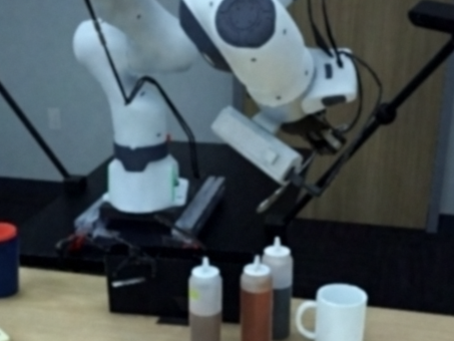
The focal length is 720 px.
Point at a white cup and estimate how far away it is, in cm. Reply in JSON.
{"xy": [347, 316], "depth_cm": 109.8}
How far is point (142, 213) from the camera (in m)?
1.544
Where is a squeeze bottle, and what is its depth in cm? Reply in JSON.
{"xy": [258, 324], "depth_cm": 108.2}
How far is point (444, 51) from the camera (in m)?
1.102
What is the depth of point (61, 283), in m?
1.373
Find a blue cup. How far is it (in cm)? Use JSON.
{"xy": [3, 285], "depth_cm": 129.8}
